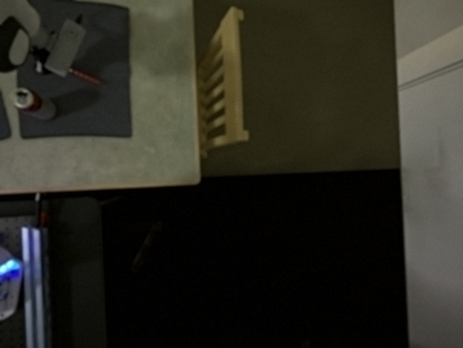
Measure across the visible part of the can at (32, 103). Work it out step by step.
Physical size ≈ 6.4 cm
Opposite edges: (28, 114), (37, 93)
Size in the image = √((37 - 28)² + (114 - 93)²) = 23 px
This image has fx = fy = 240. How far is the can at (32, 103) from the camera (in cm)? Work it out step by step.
Distance = focal length × physical size / size in the image = 240 × 6.4 / 23 = 66.8 cm
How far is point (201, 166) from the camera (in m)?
1.601
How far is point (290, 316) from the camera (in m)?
1.713
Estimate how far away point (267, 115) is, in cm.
170.6
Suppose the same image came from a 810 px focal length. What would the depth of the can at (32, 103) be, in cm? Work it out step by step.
Distance = focal length × physical size / size in the image = 810 × 6.4 / 23 = 225.4 cm
